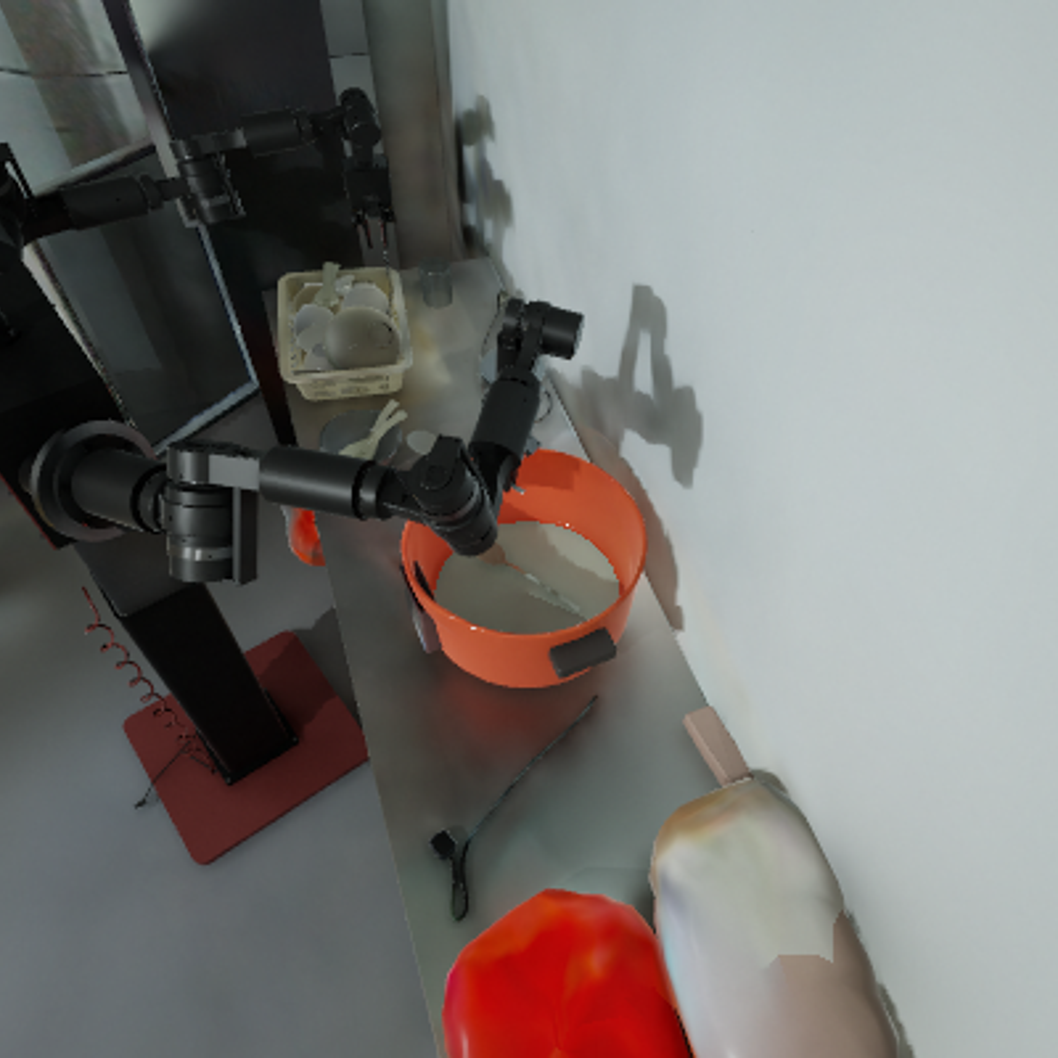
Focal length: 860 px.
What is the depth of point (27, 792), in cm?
211.5
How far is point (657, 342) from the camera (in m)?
1.380
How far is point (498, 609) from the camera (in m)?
1.611
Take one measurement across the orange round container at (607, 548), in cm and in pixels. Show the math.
Real span ≈ 43.9 cm
Opposite edges: (418, 632), (642, 520)
Span in the image = √((642 − 418)² + (632 − 520)²) = 250 px
